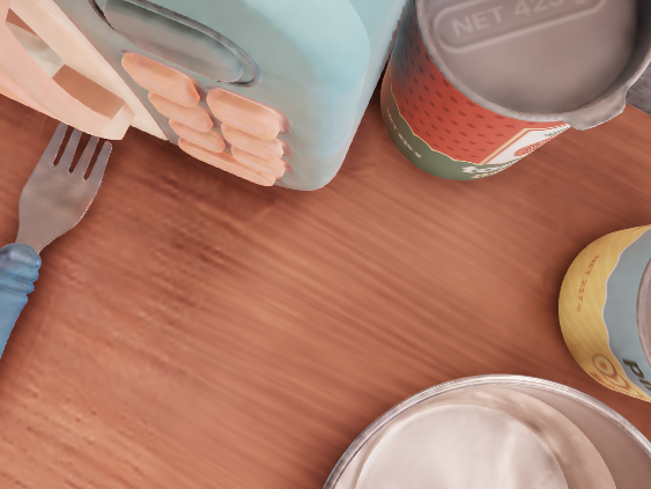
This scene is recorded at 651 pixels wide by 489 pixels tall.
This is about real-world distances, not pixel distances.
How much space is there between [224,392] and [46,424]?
6.8 centimetres

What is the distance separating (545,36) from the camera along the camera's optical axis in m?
0.16

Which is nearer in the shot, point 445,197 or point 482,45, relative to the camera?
point 482,45

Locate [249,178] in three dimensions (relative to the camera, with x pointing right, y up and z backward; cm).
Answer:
(-2.8, 2.4, -20.9)

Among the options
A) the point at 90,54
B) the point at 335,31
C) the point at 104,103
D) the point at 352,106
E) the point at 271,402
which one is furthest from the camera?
the point at 271,402

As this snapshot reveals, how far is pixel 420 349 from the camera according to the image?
0.22 metres

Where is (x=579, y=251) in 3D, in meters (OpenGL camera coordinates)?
(0.101, -0.003, -0.227)

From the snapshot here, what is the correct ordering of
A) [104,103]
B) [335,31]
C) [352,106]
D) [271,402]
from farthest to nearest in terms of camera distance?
[271,402]
[104,103]
[352,106]
[335,31]

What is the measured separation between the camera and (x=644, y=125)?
0.23 meters

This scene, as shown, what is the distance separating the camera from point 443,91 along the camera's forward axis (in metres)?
0.16

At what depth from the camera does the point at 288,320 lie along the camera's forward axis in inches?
8.74

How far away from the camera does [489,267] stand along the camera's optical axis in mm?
226

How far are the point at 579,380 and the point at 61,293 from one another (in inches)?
8.01

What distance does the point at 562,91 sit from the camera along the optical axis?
155mm

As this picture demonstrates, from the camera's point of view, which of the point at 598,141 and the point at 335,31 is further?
the point at 598,141

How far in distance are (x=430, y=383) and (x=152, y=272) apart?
116 mm

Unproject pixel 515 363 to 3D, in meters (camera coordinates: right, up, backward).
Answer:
(0.073, -0.046, -0.223)

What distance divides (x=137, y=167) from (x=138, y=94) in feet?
0.21

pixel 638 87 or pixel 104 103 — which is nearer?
pixel 104 103

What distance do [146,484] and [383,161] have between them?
15.4 cm

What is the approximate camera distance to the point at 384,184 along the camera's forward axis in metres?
0.23

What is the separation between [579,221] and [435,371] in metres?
0.08

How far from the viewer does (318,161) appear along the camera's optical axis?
157 millimetres
